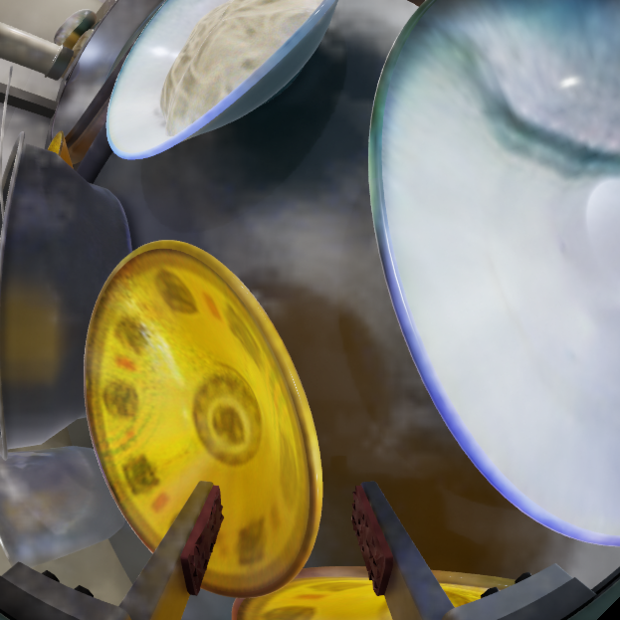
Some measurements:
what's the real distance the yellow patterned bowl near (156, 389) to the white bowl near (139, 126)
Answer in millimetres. 209 mm
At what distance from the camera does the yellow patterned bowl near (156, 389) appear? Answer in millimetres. 209 mm
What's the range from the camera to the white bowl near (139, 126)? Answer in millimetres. 193 mm
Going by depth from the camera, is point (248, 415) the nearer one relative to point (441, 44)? no
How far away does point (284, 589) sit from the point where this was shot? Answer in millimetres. 114 mm
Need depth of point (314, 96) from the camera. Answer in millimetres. 184 mm
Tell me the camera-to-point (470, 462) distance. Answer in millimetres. 137 mm
